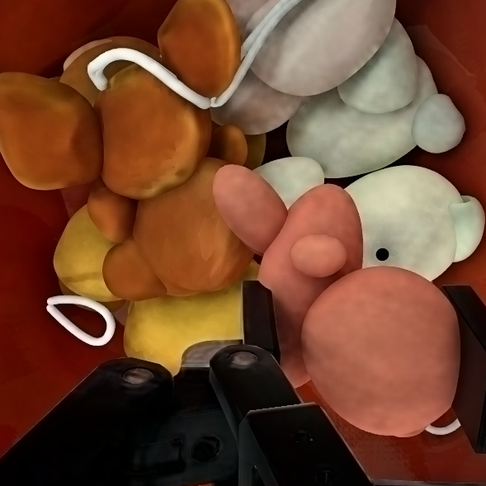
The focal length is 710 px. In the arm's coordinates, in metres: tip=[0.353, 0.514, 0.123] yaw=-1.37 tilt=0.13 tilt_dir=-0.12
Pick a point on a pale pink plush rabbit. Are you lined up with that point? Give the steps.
Pale pink plush rabbit: at (275, 8)
Going straight down, the gripper lands at: (318, 267)
Offset right in the image ≈ -0.019 m
Offset up in the image ≈ 0.073 m
Image right, in the arm's axes = (cos(yaw), sin(yaw)) = (cos(-1.37), sin(-1.37)) = (0.199, -0.980)
Image up, in the arm's axes = (-sin(yaw), cos(yaw)) = (0.980, 0.199)
Move = offset right * image right + offset up * image up = -0.019 * (0.199, -0.980) + 0.073 * (0.980, 0.199) = (0.068, 0.033) m
Target = tip + move = (0.353, 0.514) + (0.068, 0.033) = (0.421, 0.547) m
Distance to move = sqrt(0.068^2 + 0.033^2) = 0.076 m
Lined up (within 0.02 m)? 0.076 >= 0.02, so no
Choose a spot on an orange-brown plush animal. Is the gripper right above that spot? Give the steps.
Orange-brown plush animal: at (156, 153)
Going straight down, the gripper lands at: (318, 267)
Offset right in the image ≈ -0.049 m
Offset up in the image ≈ 0.037 m
Image right, in the arm's axes = (cos(yaw), sin(yaw)) = (cos(-1.37), sin(-1.37)) = (0.199, -0.980)
Image up, in the arm's axes = (-sin(yaw), cos(yaw)) = (0.980, 0.199)
Move = offset right * image right + offset up * image up = -0.049 * (0.199, -0.980) + 0.037 * (0.980, 0.199) = (0.027, 0.055) m
Target = tip + move = (0.353, 0.514) + (0.027, 0.055) = (0.380, 0.569) m
Distance to move = sqrt(0.027^2 + 0.055^2) = 0.061 m
Lined up (within 0.02 m)? 0.061 >= 0.02, so no
